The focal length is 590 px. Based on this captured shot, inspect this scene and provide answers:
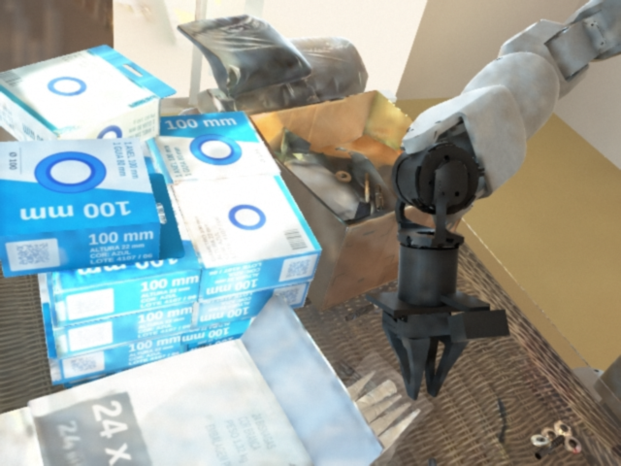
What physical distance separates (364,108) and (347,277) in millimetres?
322

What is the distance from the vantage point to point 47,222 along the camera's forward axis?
46.1 centimetres

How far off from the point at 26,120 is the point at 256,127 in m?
0.32

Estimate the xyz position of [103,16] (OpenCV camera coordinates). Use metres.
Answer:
(-0.556, -0.579, 1.578)

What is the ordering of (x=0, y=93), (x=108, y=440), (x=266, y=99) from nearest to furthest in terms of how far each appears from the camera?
(x=108, y=440), (x=0, y=93), (x=266, y=99)

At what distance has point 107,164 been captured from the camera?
0.53m

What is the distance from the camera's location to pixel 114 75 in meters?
0.63

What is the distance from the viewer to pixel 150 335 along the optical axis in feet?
1.85

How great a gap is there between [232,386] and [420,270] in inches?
8.16

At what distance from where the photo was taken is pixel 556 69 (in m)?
0.78

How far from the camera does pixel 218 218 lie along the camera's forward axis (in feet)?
1.88

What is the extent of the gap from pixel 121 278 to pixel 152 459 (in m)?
0.15

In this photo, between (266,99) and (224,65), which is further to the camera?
(266,99)

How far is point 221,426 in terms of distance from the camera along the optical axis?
1.693 feet

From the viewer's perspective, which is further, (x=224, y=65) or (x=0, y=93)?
(x=224, y=65)

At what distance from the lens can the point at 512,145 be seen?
61.4cm

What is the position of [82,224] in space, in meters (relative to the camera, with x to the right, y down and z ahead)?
(-0.181, -0.007, 0.467)
